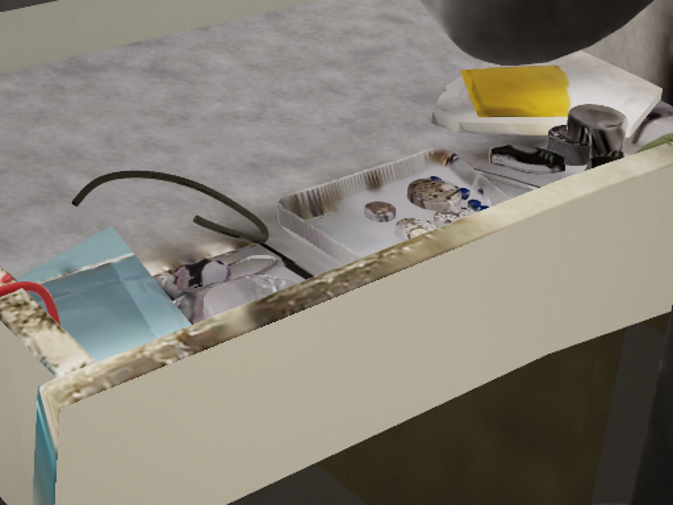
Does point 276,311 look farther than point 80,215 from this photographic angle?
No

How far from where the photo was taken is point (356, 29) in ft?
4.646

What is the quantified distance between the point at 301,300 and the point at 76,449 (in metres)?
0.133

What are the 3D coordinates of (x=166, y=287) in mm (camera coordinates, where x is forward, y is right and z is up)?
(1079, -95, -19)

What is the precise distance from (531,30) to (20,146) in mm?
727

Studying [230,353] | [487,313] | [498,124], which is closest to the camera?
[230,353]

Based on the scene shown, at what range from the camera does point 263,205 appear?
1.171m

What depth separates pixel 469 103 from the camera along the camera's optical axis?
1.305 metres

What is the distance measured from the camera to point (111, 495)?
89.1cm

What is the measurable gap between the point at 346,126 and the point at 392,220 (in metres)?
0.134

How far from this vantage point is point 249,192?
1184 mm

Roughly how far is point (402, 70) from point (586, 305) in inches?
12.97

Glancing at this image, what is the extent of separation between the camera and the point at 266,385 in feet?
3.044

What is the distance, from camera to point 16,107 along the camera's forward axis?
125.4 centimetres

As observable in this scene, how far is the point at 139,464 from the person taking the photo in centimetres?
89.4

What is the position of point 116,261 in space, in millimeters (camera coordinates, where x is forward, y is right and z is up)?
(1093, -124, -5)

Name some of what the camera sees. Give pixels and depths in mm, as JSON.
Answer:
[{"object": "watch movement", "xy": [429, 188], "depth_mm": 1189}]

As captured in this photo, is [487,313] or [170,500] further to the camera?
[487,313]
